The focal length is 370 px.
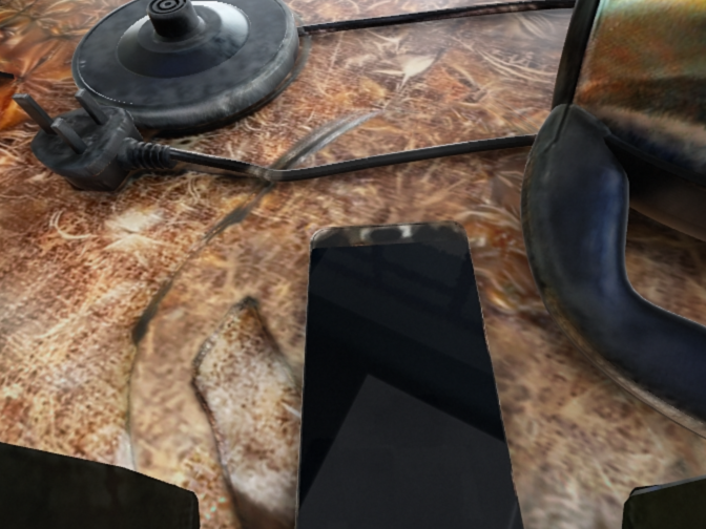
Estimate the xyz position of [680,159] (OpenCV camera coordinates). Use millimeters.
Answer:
(101, -32, 113)

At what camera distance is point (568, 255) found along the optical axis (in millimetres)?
129

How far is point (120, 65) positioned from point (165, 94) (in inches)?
1.90

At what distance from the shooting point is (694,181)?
0.11 meters

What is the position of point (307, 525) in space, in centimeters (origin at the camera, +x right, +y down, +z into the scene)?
(-1.4, 8.2, 11.6)

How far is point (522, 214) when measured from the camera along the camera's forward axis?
0.471 feet

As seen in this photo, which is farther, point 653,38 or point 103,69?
point 103,69

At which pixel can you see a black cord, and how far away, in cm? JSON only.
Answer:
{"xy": [485, 146], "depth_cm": 19.5}

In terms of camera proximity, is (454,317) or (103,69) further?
(103,69)

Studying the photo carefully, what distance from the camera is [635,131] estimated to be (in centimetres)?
12.0

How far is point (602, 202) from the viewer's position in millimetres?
128

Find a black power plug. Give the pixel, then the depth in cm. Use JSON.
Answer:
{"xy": [86, 145], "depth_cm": 19.6}

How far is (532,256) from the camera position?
13.7 cm

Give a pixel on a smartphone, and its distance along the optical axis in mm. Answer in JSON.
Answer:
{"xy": [410, 427], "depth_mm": 127}

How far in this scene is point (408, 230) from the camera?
6.70 inches

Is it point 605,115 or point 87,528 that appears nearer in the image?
point 87,528

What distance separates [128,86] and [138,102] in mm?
18

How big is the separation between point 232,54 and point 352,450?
0.24m

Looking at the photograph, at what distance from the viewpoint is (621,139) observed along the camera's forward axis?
0.12 metres

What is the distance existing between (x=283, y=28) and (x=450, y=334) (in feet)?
0.74
